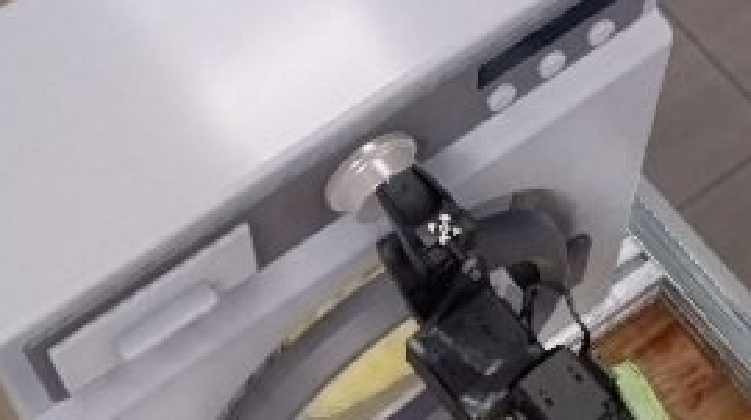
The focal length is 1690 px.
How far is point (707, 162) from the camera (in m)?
2.26
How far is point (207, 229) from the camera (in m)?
0.74
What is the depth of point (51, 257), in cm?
71.1
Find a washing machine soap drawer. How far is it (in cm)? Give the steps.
Position in the image: (87, 357)
Endpoints: (58, 375), (252, 249)
Apparent size = sqrt((252 - 58)^2 + (375 - 249)^2) = 231 px
Actual size ≈ 10.1 cm
Depth = focal length * actual size / apparent size = 1690 * 10.1 / 231 = 73.9 cm
